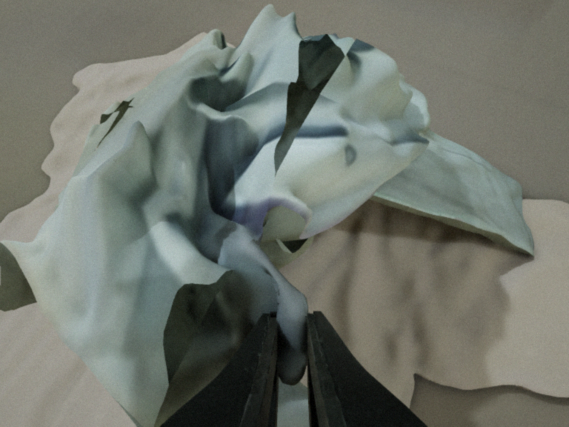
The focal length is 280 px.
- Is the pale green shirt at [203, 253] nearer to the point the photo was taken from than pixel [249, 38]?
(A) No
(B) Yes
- B
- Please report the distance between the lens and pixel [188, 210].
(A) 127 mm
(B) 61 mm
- A
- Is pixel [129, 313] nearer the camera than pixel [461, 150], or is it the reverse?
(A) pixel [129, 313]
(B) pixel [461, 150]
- A
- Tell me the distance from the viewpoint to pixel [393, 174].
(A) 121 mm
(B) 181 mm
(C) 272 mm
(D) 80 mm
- B
